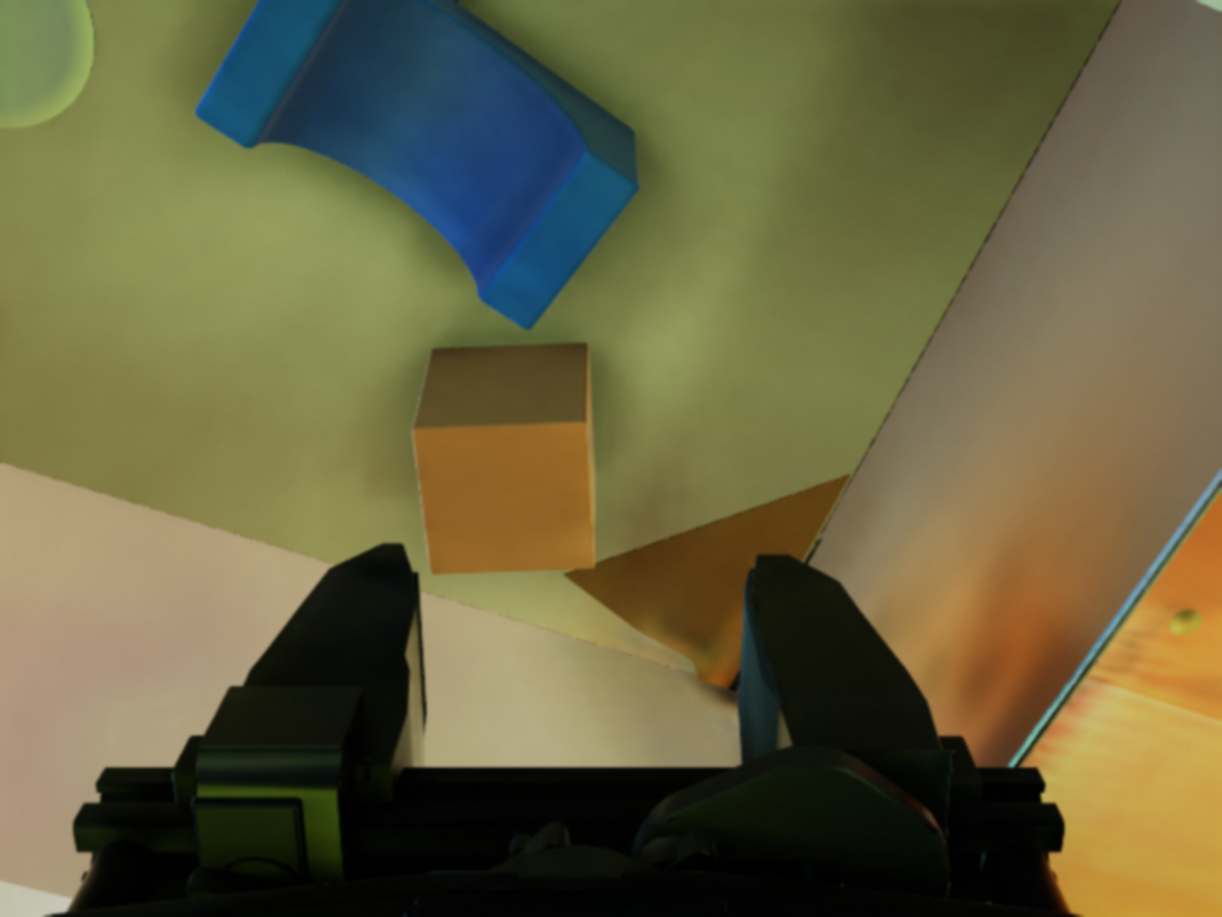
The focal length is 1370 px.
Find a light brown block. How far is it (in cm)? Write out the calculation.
Pixel: (509, 464)
Endpoints: (499, 345), (508, 571)
Size in pixels = sqrt((508 - 499)^2 + (571 - 345)^2) = 226 px
Physical size: about 4.1 cm
Distance = focal length * physical size / size in pixels = 1370 * 4.1 / 226 = 24.9 cm
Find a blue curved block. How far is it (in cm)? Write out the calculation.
Pixel: (562, 172)
Endpoints: (251, 11), (601, 237)
Size in pixels = sqrt((601 - 251)^2 + (237 - 11)^2) = 417 px
Physical size: about 5.9 cm
Distance = focal length * physical size / size in pixels = 1370 * 5.9 / 417 = 19.4 cm
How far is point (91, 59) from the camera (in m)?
0.223
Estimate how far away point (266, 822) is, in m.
0.133
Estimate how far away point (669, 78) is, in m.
0.226
